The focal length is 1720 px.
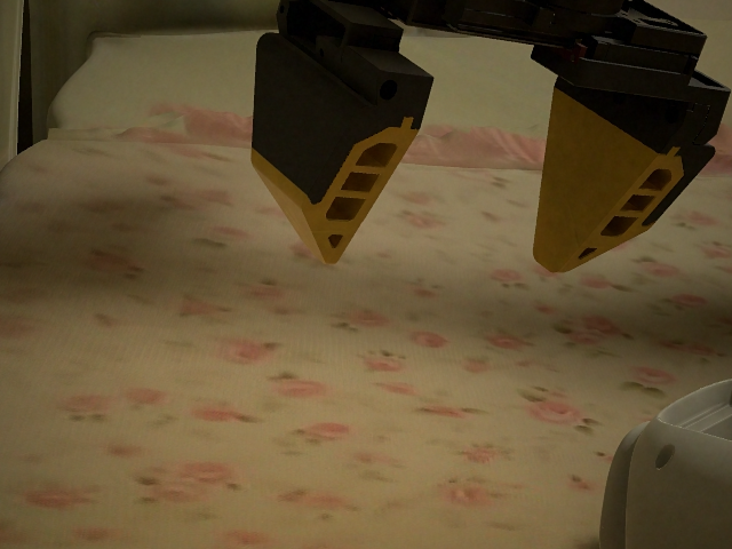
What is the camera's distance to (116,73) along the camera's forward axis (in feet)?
4.196

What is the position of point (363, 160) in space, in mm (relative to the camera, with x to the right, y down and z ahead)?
(-1, -34, 515)

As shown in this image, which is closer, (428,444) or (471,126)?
(428,444)

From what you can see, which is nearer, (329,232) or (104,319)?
(329,232)

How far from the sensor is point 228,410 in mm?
811

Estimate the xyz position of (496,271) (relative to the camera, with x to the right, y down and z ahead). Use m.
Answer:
(0.075, -0.002, 0.985)

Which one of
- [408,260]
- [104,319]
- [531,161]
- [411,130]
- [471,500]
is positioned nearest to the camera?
[411,130]

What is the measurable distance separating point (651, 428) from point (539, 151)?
1.750ft

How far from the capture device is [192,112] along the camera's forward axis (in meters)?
1.189

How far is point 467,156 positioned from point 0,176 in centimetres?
30.6

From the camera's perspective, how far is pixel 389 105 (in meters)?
0.498

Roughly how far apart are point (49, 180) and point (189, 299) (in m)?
0.192

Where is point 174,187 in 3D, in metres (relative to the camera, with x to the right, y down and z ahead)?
(-0.119, -0.054, 1.063)

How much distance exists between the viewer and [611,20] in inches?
20.96

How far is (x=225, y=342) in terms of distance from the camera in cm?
87.7

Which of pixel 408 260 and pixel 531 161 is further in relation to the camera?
pixel 531 161

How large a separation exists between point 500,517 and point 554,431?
8.9 cm

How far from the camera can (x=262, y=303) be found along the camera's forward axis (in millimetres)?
920

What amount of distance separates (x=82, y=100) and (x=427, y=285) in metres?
0.381

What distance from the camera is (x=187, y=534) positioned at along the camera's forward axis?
70.3cm

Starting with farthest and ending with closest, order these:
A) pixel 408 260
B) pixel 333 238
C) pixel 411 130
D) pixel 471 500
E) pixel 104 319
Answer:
pixel 408 260 → pixel 104 319 → pixel 471 500 → pixel 333 238 → pixel 411 130

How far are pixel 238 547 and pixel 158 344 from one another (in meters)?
0.198

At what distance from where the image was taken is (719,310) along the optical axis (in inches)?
37.74
